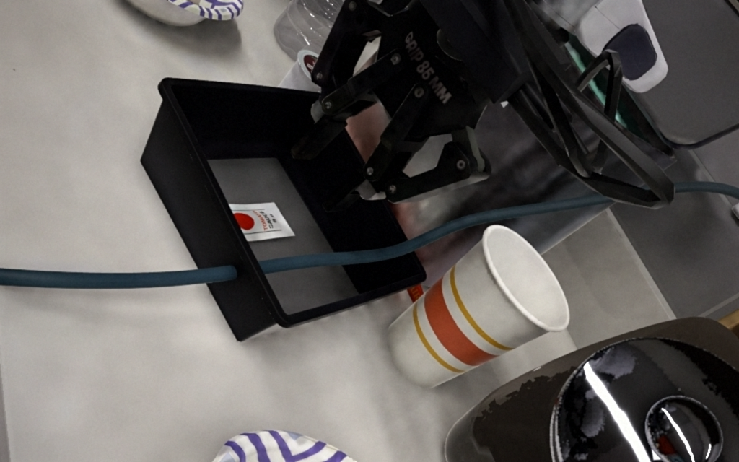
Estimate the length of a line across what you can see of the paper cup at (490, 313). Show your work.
True span: about 13.3 cm
Edge pixels: (418, 386), (544, 260)
Span in the image = sqrt((544 - 418)^2 + (386 - 260)^2) = 178 px
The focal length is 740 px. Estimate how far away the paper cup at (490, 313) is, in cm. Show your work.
Depth = focal length * true span / span in the image = 740 * 13.3 / 178 = 55.3 cm
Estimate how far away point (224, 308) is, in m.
0.453
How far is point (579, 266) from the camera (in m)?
0.803
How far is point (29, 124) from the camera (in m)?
0.439
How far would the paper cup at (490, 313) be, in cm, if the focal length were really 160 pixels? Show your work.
Depth = focal length * true span / span in the image = 160 * 13.3 / 178 = 12.0 cm
